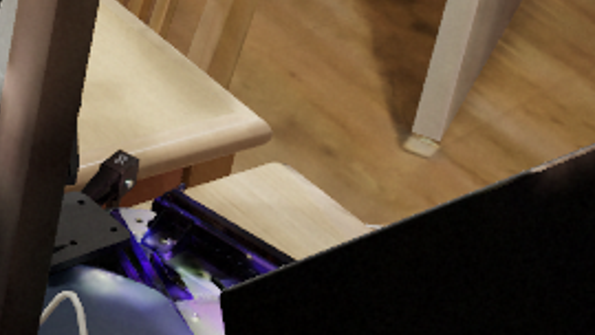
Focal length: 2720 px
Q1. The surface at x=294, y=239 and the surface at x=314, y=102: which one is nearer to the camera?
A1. the surface at x=294, y=239

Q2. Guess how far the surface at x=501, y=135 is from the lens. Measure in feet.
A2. roughly 13.1 ft

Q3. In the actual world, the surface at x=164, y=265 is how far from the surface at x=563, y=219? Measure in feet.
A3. roughly 1.6 ft

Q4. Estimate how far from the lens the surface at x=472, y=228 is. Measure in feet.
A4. roughly 5.4 ft

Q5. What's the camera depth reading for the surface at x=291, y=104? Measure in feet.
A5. roughly 12.9 ft

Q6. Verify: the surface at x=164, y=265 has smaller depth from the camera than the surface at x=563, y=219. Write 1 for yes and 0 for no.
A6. 0

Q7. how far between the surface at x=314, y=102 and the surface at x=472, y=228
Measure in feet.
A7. roughly 7.6 ft

